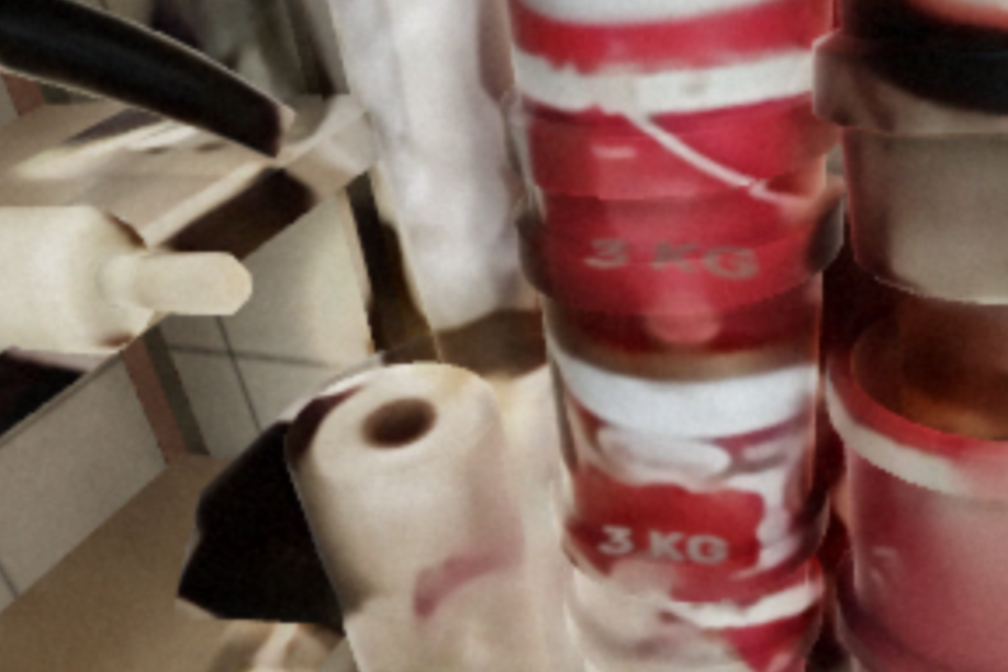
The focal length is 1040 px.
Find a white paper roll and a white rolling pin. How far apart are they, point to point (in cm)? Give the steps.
White paper roll: at (442, 582), depth ≈ 61.3 cm
White rolling pin: at (54, 253), depth ≈ 41.3 cm
Difference in the image plane ≈ 21.0 cm
Depth difference = 61.3 - 41.3 = 20.0 cm
Distance = sqrt(difference in the image plane^2 + depth difference^2) = sqrt(21.0^2 + 20.0^2) = 29.0 cm
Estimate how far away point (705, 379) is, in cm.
57.9
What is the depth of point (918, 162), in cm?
43.4
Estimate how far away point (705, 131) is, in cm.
49.1
